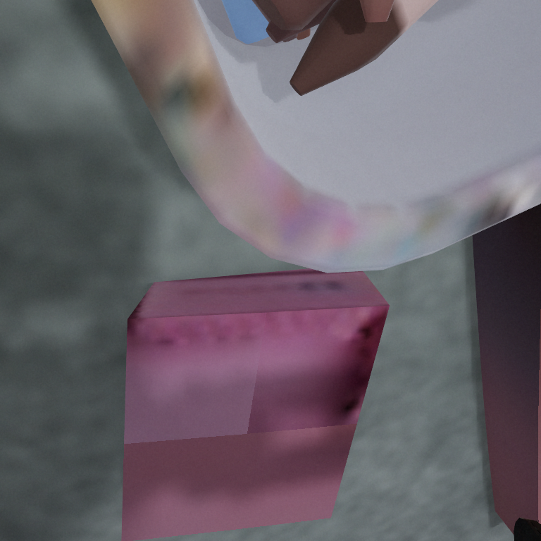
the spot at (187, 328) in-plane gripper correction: Left 1.5 centimetres / up 2.3 centimetres.
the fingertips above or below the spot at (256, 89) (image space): Below.
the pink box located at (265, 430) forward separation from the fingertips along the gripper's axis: 3.2 centimetres.
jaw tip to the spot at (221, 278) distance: 6.0 centimetres.
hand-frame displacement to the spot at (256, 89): Right 0.2 centimetres / up 7.5 centimetres / forward 0.6 centimetres.
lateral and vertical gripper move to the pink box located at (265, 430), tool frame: Right 0.3 centimetres / down 1.1 centimetres.
